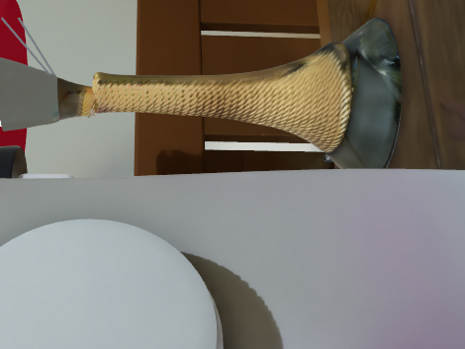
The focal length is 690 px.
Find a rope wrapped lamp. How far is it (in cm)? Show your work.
Location: (366, 87)
Edges: (57, 93), (401, 93)
Apparent size = 401 − 57 = 344 px
Real size ≈ 28.8 cm
Depth = focal length × real size / apparent size = 690 × 28.8 / 344 = 57.8 cm
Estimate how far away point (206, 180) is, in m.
0.22
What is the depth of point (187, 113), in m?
0.61
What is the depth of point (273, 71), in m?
0.61
